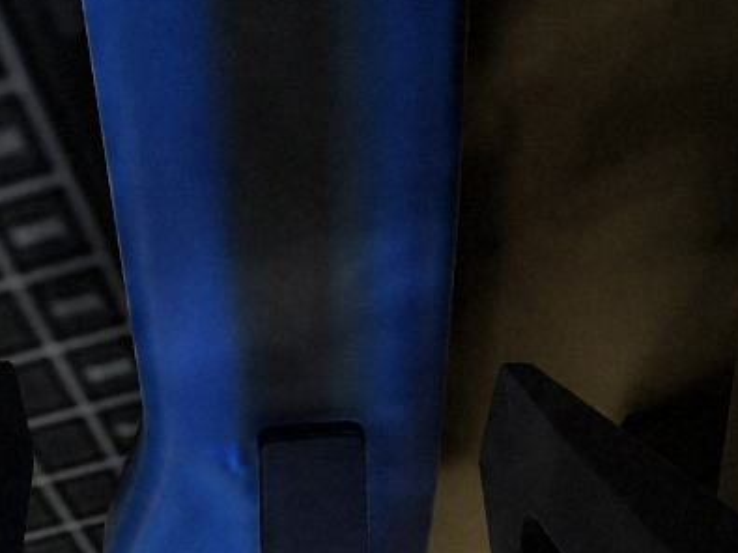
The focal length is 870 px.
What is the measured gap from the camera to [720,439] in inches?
4.59

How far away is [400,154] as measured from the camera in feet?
0.241

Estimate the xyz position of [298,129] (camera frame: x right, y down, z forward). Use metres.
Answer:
(-0.006, -0.012, 0.070)

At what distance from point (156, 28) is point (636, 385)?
8.4 cm

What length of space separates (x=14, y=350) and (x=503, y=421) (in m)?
0.053

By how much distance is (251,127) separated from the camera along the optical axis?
0.227 feet

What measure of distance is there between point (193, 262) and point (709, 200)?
0.061 m

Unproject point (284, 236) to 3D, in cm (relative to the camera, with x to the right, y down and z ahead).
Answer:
(-0.8, -0.3, 7.6)

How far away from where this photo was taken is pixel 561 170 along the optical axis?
0.323ft

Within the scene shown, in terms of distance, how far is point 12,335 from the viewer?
9.2 centimetres

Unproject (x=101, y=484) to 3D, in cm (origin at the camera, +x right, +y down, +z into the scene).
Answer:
(-3.5, 2.7, 10.8)

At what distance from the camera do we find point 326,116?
0.070m

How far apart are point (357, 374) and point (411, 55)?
0.033 metres

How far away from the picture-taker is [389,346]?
0.086 m

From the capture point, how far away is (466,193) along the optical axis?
0.097 metres

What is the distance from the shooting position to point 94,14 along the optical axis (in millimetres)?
62
